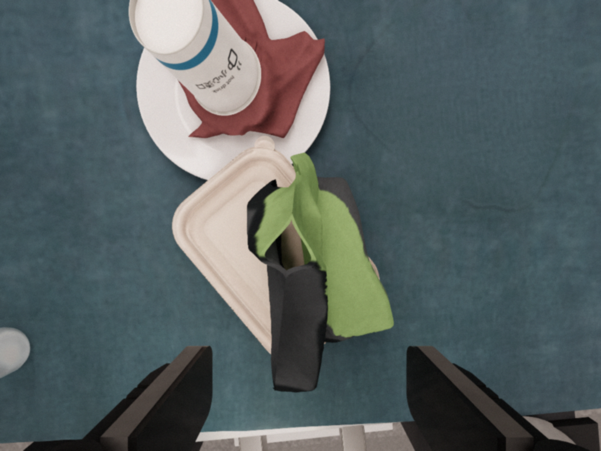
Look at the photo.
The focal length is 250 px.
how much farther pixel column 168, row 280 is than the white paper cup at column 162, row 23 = 11.8 cm.
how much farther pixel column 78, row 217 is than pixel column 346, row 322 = 7.6 cm.
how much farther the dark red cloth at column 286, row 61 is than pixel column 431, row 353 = 17.7 cm.
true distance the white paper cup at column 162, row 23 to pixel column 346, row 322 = 24.5 cm.
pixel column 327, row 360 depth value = 27.9 cm.
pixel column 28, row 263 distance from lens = 27.7 cm.
